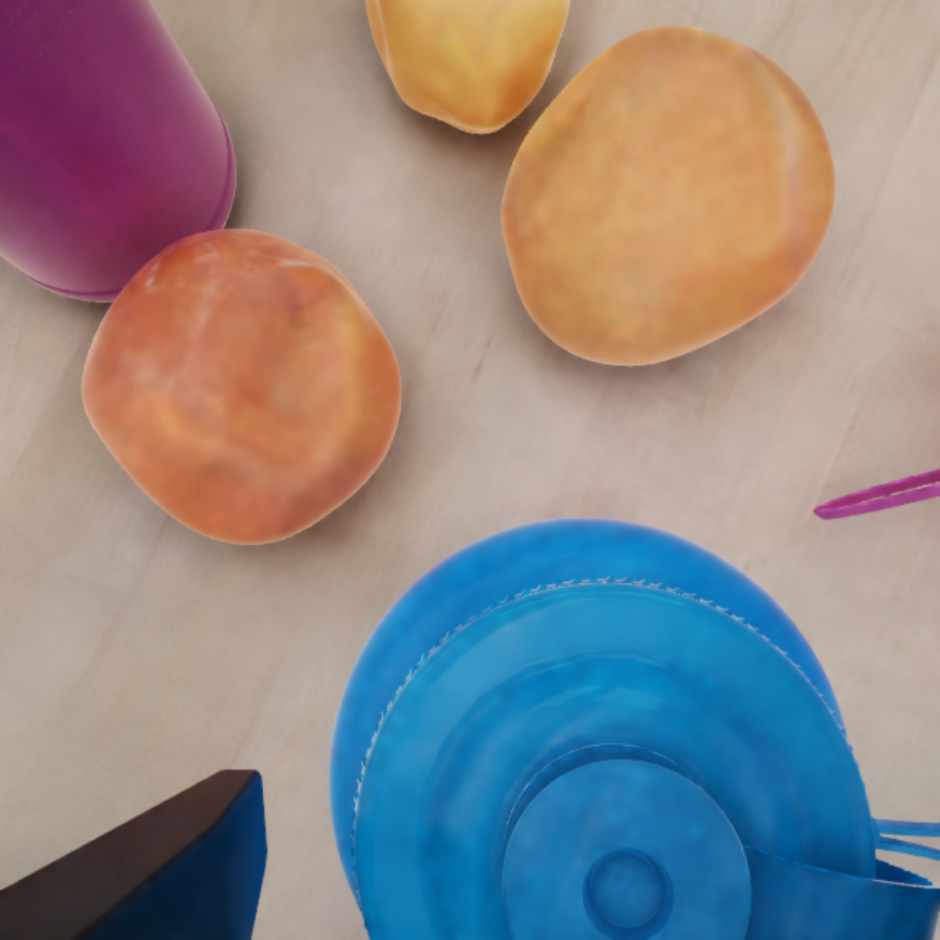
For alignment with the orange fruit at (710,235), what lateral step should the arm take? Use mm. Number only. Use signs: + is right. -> 30
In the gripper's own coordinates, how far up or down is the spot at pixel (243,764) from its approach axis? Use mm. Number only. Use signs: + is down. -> 71
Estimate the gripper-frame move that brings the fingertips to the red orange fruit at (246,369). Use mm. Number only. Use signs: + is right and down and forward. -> (-68, -35, 121)
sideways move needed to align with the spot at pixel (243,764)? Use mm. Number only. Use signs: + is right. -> -81
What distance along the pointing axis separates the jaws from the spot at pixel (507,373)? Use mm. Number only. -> 187
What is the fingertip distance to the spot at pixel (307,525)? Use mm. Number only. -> 150
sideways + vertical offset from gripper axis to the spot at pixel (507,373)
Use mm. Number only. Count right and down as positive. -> (-13, -28)
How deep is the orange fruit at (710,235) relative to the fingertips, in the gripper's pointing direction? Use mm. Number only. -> 129
